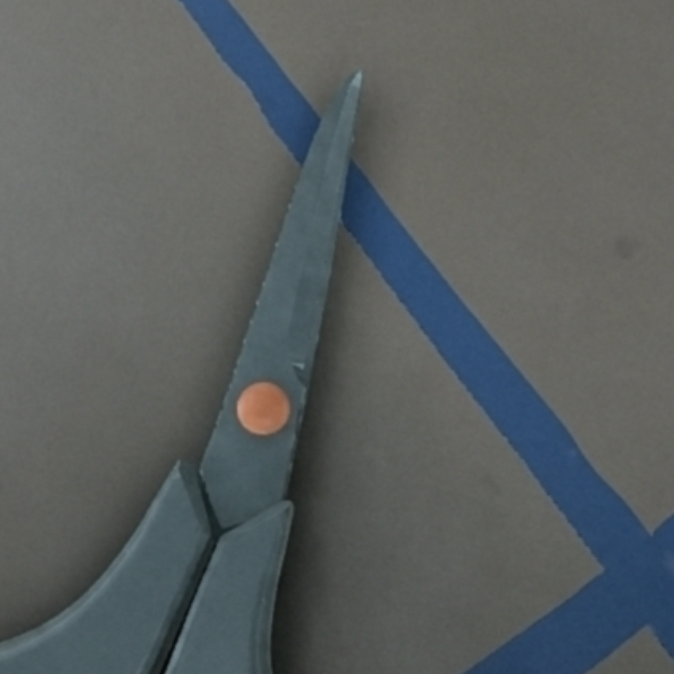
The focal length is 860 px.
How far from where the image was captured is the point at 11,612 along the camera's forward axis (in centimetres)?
15.9

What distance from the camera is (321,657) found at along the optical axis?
156 mm

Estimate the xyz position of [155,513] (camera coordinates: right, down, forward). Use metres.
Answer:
(-0.032, 0.031, 0.154)

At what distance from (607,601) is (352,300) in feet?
0.23

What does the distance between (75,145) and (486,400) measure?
0.11 metres

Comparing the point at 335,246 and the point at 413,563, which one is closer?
the point at 413,563

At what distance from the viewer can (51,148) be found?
19.4 cm

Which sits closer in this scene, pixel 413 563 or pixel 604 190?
pixel 413 563

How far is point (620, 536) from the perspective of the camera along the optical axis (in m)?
0.16

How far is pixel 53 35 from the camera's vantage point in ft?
0.68

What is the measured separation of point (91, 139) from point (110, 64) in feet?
0.07

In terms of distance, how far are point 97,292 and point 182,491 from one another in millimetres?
50

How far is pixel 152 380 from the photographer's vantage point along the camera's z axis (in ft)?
0.57

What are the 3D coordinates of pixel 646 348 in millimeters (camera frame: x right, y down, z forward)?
(59, 2, 175)

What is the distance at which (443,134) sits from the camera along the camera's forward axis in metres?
0.19

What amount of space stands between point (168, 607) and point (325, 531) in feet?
0.10

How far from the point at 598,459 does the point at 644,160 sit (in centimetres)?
6.7

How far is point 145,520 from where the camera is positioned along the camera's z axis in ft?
0.51

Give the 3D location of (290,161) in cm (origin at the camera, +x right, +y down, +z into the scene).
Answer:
(-1.0, -3.9, 19.1)

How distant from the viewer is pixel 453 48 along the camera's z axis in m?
0.20
